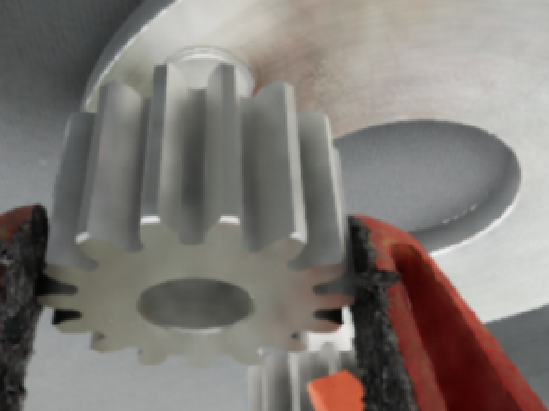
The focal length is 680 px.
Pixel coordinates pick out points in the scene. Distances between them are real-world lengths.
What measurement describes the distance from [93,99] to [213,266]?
2.02 inches

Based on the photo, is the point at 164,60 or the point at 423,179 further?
the point at 423,179

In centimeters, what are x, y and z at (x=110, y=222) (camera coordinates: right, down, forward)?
(-1.9, 0.2, 7.8)

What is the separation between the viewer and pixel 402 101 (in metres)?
0.123

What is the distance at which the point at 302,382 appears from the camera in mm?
160

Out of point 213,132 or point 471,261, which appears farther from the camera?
point 471,261

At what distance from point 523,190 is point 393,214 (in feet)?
0.102

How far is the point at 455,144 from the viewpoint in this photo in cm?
14.6

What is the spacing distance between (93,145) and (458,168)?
3.68 inches

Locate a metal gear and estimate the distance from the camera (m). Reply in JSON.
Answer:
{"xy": [250, 205], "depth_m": 0.083}

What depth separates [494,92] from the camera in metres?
0.122

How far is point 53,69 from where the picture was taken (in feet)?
0.402

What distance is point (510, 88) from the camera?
0.122 meters

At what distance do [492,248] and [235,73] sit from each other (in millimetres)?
100

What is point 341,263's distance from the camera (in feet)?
0.272

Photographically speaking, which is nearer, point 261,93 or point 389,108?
point 261,93

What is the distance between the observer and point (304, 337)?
10.1 centimetres

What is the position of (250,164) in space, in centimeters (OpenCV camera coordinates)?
(-0.3, -0.5, 8.7)
